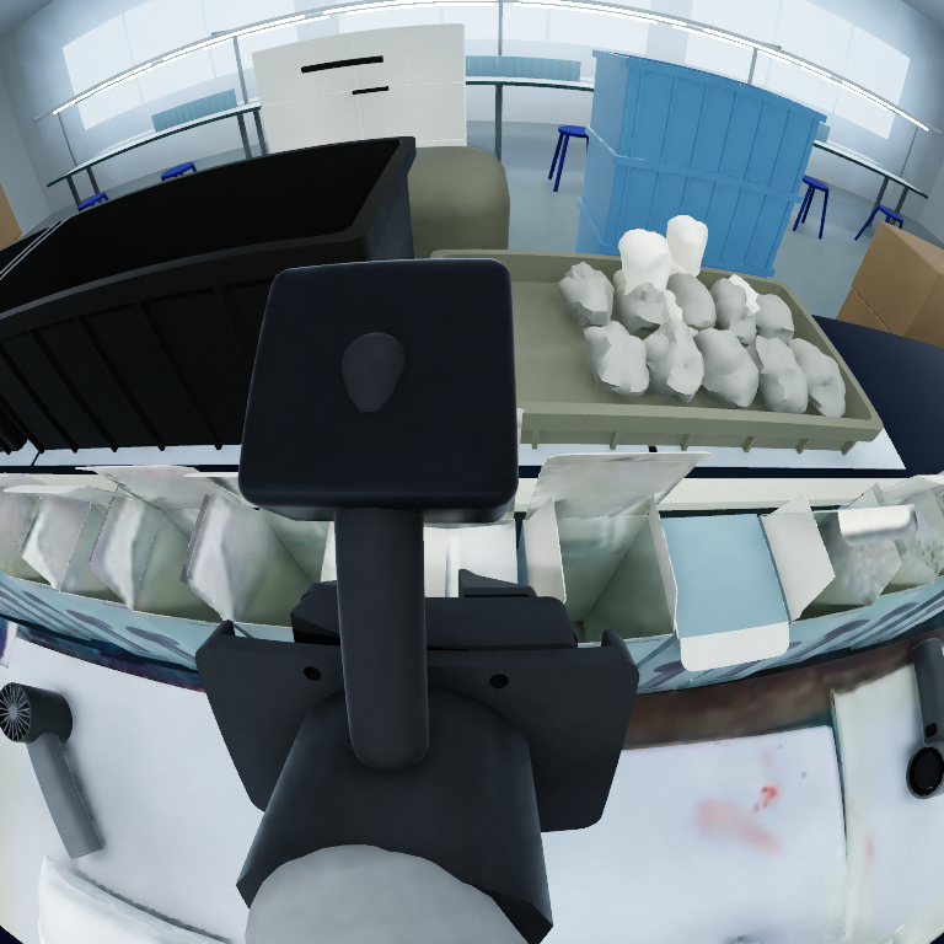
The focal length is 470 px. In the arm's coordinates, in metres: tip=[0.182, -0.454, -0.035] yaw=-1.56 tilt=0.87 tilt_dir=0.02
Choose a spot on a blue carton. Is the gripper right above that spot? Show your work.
Blue carton: pixel (836, 559)
Spot straight below the gripper: (441, 598)
Gap right in the picture ~ 0.249 m
Gap up in the picture ~ 0.015 m
Picture right, in the arm's axes = (cos(yaw), sin(yaw)) = (cos(-1.56), sin(-1.56)) = (0.011, -1.000)
Picture up, in the arm's axes = (-sin(yaw), cos(yaw)) = (1.000, 0.011)
Move = gap right * picture right + gap up * picture up = 0.249 * (0.011, -1.000) + 0.015 * (1.000, 0.011) = (0.018, -0.249) m
New position = tip + move = (0.182, -0.454) + (0.018, -0.249) = (0.200, -0.703) m
Distance to move = sqrt(0.018**2 + (-0.249)**2) = 0.250 m
Lined up (within 0.02 m)? 0.250 >= 0.02, so no
